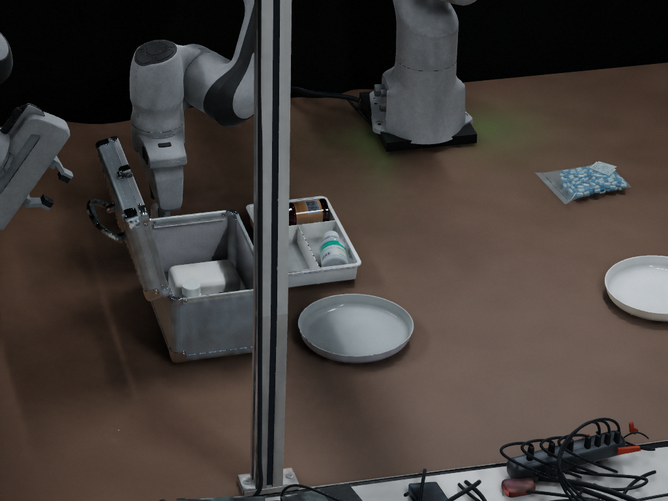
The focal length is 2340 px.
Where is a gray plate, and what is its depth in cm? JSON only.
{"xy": [324, 326], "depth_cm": 373.3}
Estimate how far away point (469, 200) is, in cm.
409.8
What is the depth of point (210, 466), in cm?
341.2
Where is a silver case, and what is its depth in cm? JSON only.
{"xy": [209, 329], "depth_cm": 361.7}
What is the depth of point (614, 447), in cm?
341.2
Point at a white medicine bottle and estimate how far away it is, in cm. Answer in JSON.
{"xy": [337, 248], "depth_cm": 385.5}
